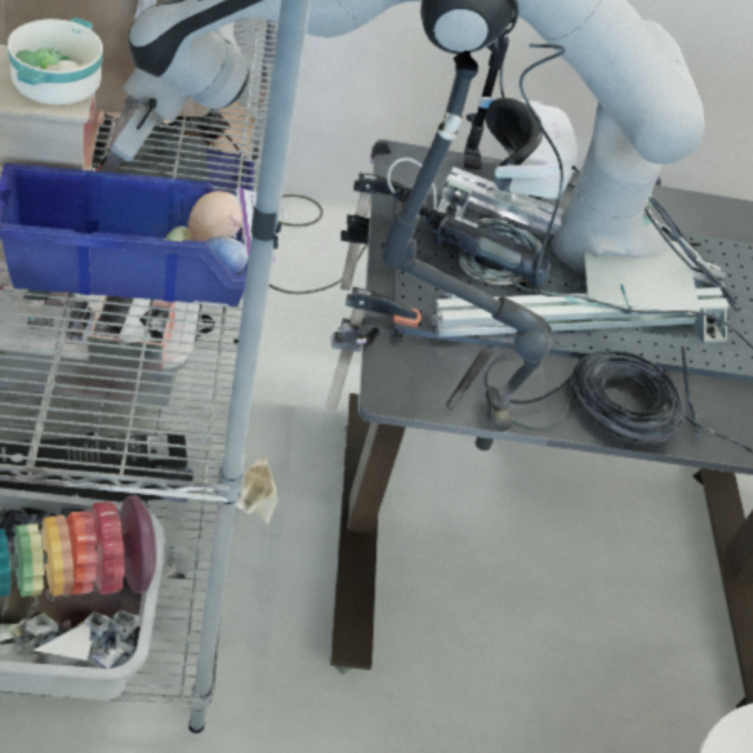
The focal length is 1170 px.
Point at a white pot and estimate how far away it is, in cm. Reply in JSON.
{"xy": [80, 43], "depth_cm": 165.0}
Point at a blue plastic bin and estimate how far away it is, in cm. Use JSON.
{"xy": [34, 223], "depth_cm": 168.7}
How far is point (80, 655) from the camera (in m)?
1.751
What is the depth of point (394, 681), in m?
2.109
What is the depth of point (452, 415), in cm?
158.2
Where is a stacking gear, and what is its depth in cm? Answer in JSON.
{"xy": [85, 555], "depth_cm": 177.5}
